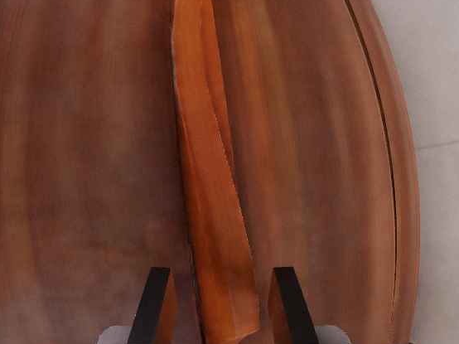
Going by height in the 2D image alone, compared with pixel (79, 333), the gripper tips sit higher.
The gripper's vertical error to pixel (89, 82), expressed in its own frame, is 8.4 centimeters up.
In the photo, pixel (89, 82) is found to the left of the gripper.
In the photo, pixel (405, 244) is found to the right of the gripper.
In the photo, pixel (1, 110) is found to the left of the gripper.
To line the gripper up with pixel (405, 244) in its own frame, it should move 15.8 centimeters right and 3.6 centimeters down.
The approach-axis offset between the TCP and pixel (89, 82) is 5.1 centimeters.
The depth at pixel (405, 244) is 18.0 centimeters.
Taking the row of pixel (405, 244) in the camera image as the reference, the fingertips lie below it.
